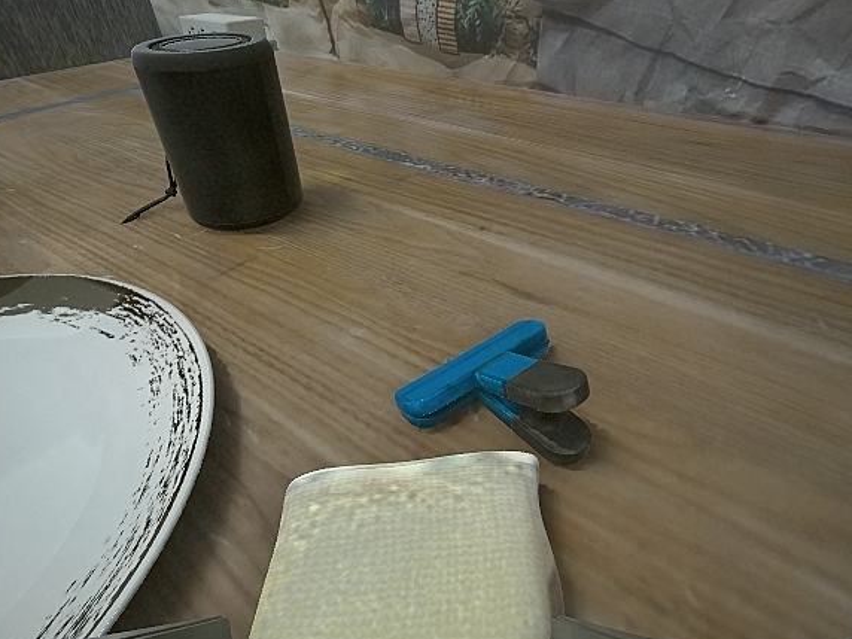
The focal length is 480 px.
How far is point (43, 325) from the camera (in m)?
0.24
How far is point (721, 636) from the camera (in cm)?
13.5
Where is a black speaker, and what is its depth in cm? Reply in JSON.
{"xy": [221, 87], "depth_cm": 26.9}
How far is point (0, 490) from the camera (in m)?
0.17
